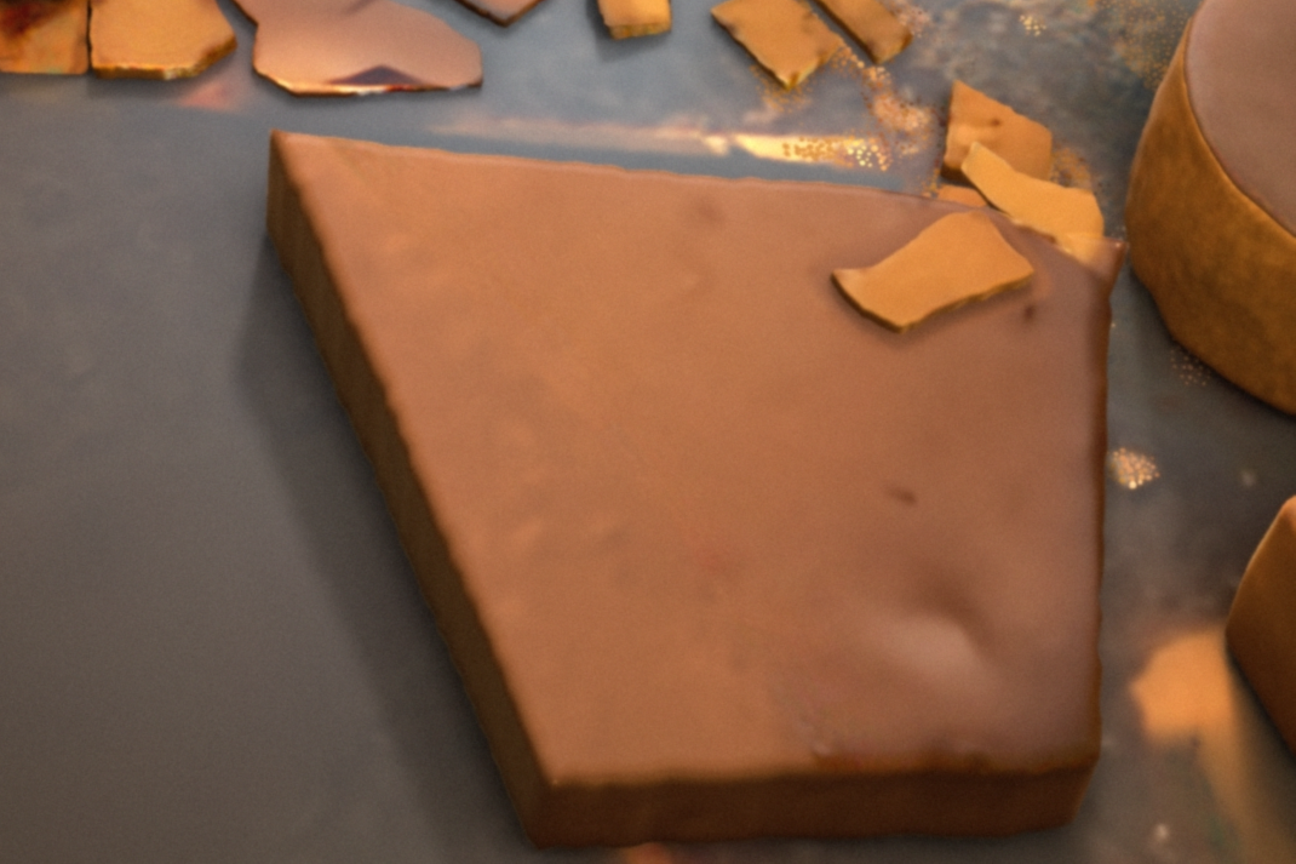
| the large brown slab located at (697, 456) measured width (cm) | 20 |
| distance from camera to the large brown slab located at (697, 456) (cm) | 86 |
